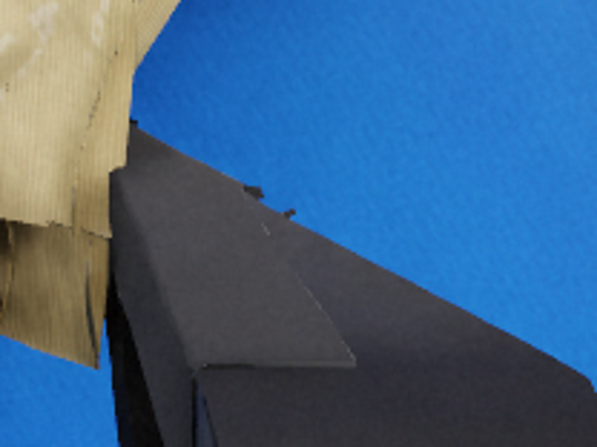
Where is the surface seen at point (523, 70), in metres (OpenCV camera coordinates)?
(0.033, -0.023, 0.223)

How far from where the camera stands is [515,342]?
0.098m

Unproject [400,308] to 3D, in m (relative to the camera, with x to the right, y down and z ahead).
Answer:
(0.007, 0.006, 0.104)

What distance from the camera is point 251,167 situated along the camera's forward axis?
21.8 centimetres

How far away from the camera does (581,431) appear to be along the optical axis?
0.089 m

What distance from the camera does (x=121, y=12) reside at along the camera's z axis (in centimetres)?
13.3

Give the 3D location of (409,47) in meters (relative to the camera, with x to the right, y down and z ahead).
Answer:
(0.016, -0.026, 0.220)

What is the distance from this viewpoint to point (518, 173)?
225mm

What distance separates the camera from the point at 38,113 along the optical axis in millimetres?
137

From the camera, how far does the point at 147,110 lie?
215mm

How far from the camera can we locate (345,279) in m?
0.109

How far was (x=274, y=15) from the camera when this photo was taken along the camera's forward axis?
0.216 metres
